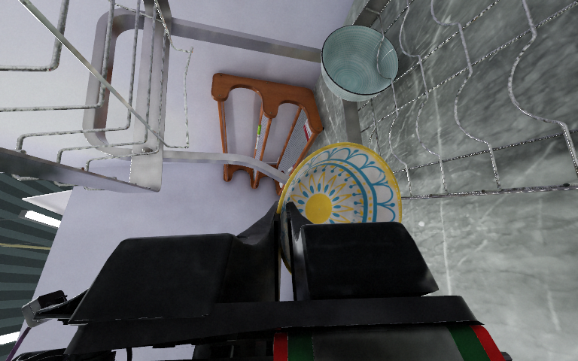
Which way is the silver metal dish rack at x=146, y=165 from the gripper, left or right? left
how far till the fingertips are even with the silver metal dish rack at x=146, y=165
Roughly is fine. 6 centimetres
Would the tool's pointing direction hit within 5 centimetres of the light green bowl at x=359, y=59? no
would 10 centimetres of forward travel leave the gripper short of the light green bowl at x=359, y=59 yes
